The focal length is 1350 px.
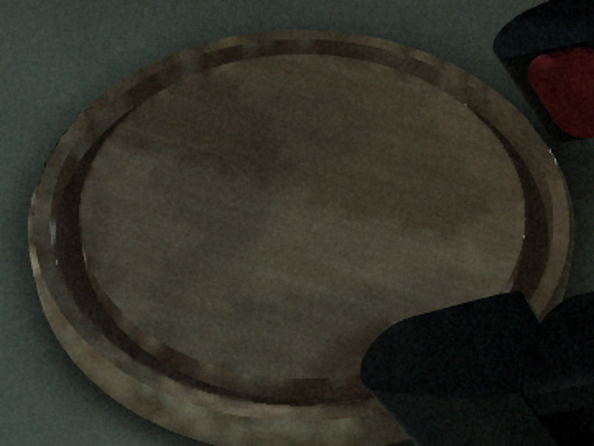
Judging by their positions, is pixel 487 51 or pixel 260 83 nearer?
pixel 260 83

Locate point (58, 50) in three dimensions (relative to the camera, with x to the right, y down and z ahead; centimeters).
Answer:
(-8.7, -6.3, 49.8)

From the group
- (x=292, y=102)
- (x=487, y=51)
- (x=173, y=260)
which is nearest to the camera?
(x=173, y=260)

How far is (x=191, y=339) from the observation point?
38.7cm

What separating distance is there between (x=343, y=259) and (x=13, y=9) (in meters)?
0.185

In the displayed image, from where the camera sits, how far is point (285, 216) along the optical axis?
419 mm

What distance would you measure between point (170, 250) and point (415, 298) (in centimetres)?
7.6

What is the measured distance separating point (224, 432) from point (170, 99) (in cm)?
13.1

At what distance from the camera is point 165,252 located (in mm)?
409

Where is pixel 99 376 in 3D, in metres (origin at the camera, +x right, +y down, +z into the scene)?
(-0.056, 0.044, 0.388)

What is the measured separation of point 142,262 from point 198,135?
5.7cm

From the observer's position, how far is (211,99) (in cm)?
45.6

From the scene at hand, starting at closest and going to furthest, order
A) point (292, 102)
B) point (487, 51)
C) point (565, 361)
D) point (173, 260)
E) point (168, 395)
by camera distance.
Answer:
1. point (565, 361)
2. point (168, 395)
3. point (173, 260)
4. point (292, 102)
5. point (487, 51)

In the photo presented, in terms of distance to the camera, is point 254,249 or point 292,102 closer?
point 254,249

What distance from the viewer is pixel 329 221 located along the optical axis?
1.371 ft

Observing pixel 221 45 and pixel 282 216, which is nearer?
pixel 282 216

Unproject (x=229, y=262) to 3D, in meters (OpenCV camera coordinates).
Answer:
(-0.020, 0.012, 0.407)

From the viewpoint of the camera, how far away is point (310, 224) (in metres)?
0.417

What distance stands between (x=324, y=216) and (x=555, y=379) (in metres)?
0.132

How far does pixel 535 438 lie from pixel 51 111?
0.230 meters

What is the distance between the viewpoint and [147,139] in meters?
0.443

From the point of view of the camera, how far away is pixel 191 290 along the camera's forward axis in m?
0.399

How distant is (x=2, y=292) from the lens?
421mm
